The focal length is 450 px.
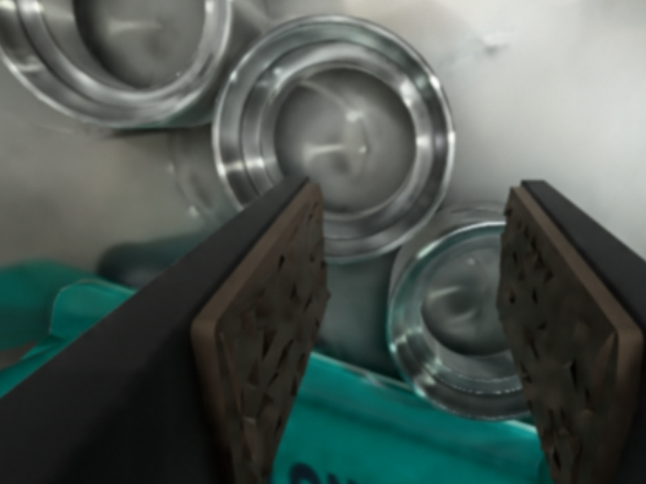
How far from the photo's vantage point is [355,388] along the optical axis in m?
0.179

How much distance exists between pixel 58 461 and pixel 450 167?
0.404 ft

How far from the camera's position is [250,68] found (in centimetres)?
14.1

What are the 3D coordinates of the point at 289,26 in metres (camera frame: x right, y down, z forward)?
(-0.008, -0.061, 0.131)

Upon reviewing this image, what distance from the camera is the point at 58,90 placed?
154 mm

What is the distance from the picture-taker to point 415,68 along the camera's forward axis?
5.16 inches

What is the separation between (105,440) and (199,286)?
0.016 metres

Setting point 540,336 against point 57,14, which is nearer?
point 540,336

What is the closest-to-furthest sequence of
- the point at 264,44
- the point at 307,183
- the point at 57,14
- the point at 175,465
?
the point at 175,465
the point at 307,183
the point at 264,44
the point at 57,14

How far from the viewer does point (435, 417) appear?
6.87 inches

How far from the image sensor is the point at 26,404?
0.031 m

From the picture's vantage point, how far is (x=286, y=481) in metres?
0.137

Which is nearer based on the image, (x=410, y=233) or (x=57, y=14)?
(x=410, y=233)

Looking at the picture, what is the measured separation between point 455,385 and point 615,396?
0.446 ft

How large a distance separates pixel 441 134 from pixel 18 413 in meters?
0.125

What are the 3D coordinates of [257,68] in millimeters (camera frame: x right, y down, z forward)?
(-18, -52, 141)

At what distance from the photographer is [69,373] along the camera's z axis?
3.3 centimetres
